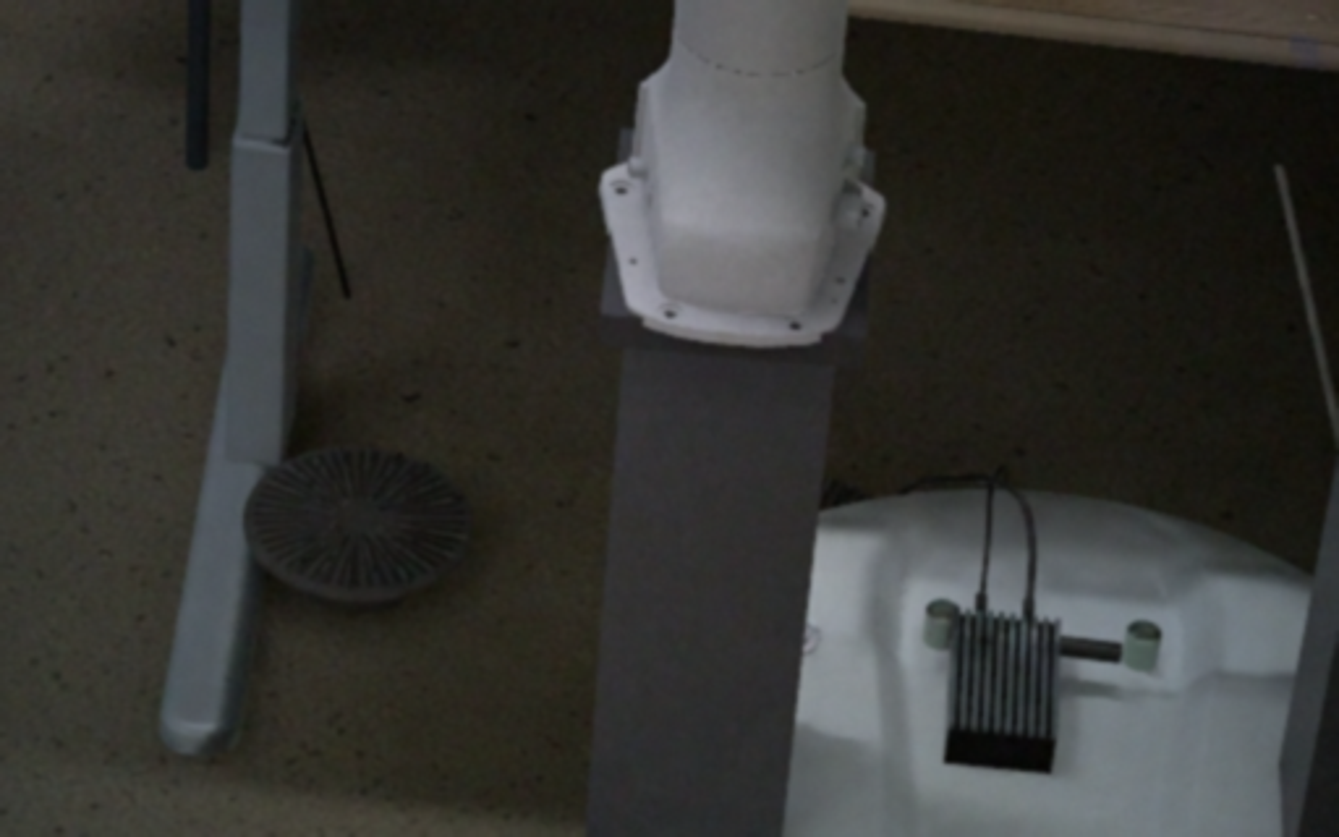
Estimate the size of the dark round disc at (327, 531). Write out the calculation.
True size ≈ 19.3 cm
Edge pixels: (245, 536), (473, 523)
Apparent size = √((473 − 245)² + (536 − 523)²) = 228 px
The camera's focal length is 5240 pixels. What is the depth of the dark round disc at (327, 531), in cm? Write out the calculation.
Depth = focal length × true size ÷ apparent size = 5240 × 19.3 ÷ 228 = 443.6 cm
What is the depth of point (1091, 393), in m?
4.726
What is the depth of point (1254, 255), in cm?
490.4
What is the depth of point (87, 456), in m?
4.562
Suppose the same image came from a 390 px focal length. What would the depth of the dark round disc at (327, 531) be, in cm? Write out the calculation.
Depth = focal length × true size ÷ apparent size = 390 × 19.3 ÷ 228 = 33.0 cm
